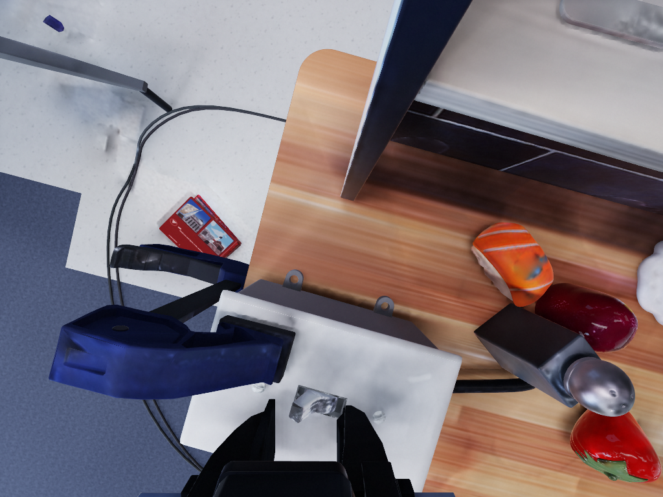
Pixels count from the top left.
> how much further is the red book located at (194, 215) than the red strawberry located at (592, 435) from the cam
The red book located at (194, 215) is 51.4 centimeters farther back.
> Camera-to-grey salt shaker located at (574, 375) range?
About 13.3 centimeters.
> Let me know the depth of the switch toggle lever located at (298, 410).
Maybe 12.2 centimeters.
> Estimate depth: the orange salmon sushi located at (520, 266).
The orange salmon sushi located at (520, 266) sits about 17.2 centimeters away.
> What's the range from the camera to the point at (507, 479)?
20.5 centimeters, roughly.
